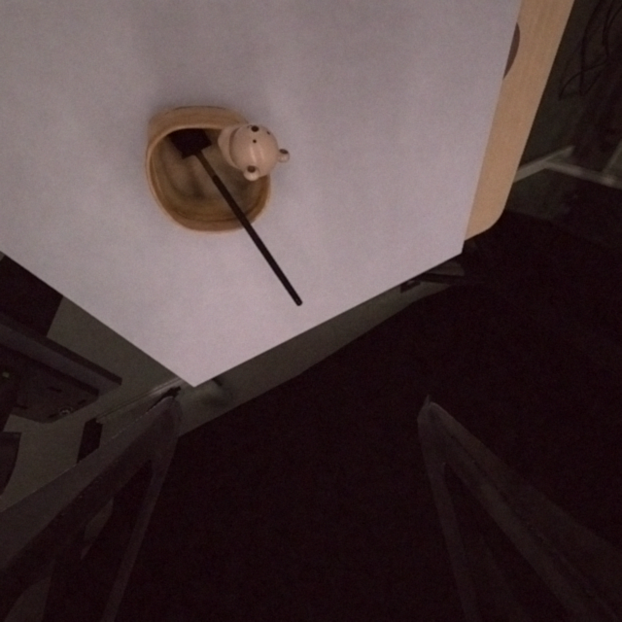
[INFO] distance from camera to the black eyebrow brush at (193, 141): 19cm
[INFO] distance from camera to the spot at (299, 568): 126cm
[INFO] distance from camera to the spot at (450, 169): 33cm
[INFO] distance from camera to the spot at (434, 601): 108cm
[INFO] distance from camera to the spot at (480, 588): 7cm
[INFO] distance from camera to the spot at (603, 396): 127cm
